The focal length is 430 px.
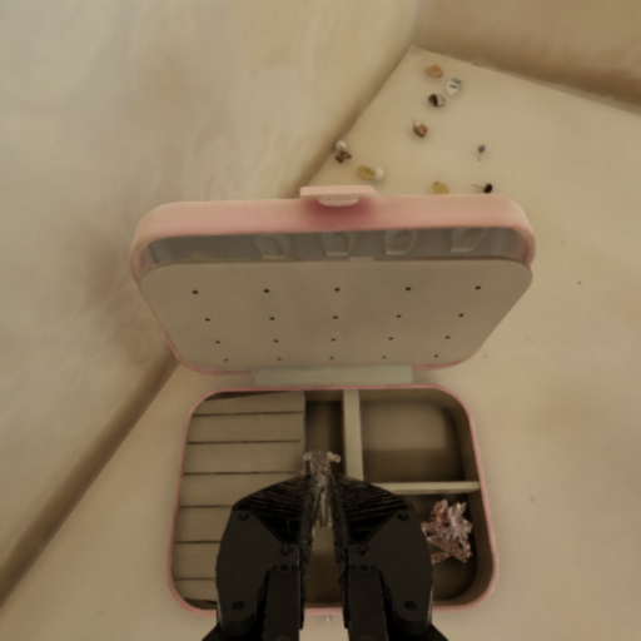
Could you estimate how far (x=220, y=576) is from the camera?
0.115 m

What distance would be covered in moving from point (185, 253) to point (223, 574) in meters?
0.122

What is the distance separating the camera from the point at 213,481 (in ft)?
0.735

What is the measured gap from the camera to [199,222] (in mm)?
155

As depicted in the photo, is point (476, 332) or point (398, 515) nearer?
point (398, 515)

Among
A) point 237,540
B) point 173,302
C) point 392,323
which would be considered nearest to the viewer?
point 237,540

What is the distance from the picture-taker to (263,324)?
19.6cm

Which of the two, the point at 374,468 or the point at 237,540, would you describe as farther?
the point at 374,468

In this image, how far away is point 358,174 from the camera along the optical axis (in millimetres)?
356

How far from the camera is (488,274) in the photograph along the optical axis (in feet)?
0.542

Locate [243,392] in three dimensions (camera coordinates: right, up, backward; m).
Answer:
(-0.044, -0.041, -0.247)

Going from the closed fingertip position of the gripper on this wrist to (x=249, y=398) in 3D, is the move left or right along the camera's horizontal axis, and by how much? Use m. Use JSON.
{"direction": "left", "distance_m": 0.041}

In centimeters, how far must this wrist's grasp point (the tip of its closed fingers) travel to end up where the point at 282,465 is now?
3.6

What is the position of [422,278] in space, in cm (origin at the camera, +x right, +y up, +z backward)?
(3.9, 1.6, -16.6)

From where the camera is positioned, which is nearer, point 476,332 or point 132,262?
point 132,262

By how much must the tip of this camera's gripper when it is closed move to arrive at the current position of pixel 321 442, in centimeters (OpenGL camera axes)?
(-0.1, 0.3, -5.7)

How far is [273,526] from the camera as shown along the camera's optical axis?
139mm

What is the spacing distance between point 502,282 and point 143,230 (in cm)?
13.8

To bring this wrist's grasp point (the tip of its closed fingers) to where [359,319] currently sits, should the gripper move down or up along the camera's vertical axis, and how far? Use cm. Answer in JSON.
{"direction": "up", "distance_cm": 7.6}

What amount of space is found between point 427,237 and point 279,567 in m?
0.133

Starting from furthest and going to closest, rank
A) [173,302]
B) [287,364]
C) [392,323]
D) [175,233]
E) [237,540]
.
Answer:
[287,364] > [392,323] > [173,302] > [175,233] > [237,540]

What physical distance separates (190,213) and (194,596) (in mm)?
174

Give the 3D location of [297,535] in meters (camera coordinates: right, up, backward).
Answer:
(-0.007, -0.067, -0.134)

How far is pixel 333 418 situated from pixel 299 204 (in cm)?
14.5

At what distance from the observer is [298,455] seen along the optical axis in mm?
230

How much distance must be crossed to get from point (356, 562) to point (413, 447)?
0.462ft

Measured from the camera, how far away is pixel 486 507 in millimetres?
216
